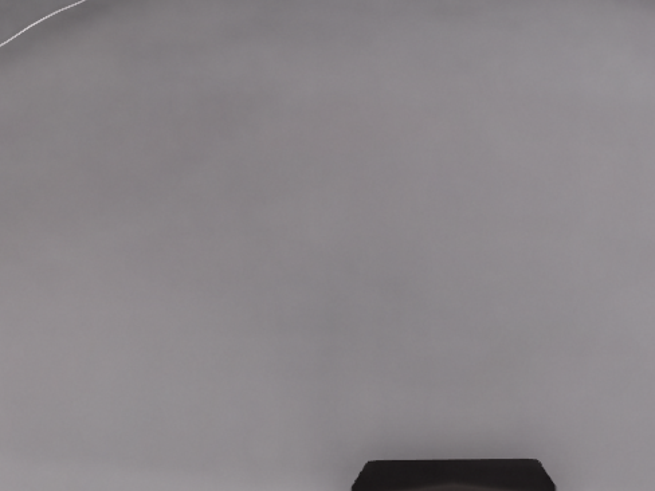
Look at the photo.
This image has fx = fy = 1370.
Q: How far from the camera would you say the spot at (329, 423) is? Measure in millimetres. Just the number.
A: 114
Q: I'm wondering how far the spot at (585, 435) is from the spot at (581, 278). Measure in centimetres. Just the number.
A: 1.3
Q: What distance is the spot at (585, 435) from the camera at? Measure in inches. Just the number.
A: 4.4
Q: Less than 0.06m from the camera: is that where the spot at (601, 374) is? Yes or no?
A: no
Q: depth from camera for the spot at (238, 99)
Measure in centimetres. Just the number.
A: 11.4
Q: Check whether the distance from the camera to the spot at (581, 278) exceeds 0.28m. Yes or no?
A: no
